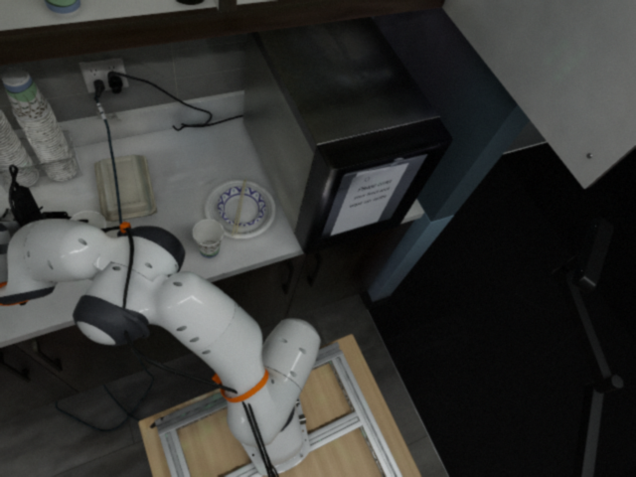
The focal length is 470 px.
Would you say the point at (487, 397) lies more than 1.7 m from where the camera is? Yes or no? yes
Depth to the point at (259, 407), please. 0.8 m
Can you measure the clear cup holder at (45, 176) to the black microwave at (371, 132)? 1.0 m
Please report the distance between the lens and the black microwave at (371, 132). 1.2 m
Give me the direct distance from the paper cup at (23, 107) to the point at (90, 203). 0.3 m
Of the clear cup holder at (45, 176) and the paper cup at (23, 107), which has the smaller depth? the paper cup
